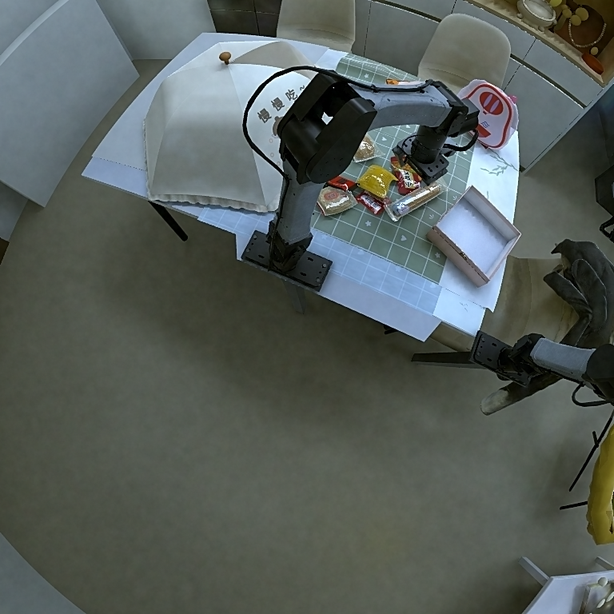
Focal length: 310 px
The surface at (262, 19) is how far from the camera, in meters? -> 1.29 m
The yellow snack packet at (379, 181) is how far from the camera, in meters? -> 0.72 m
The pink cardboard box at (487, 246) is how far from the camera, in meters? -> 0.73 m
